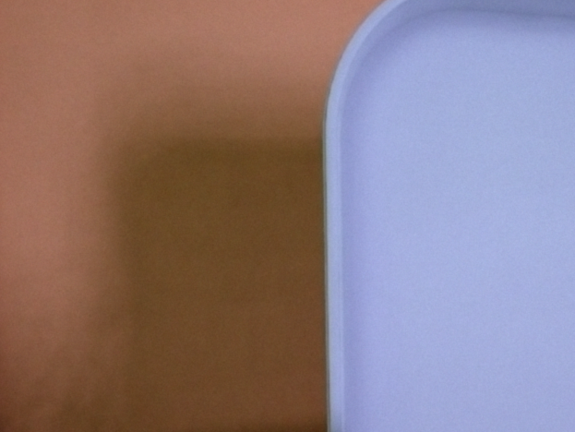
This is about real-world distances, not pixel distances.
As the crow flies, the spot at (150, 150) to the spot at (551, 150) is 174 mm.
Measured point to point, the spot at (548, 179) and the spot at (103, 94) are 187 mm apart.
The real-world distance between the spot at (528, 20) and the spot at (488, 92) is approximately 17 mm.
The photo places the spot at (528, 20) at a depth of 129 mm.
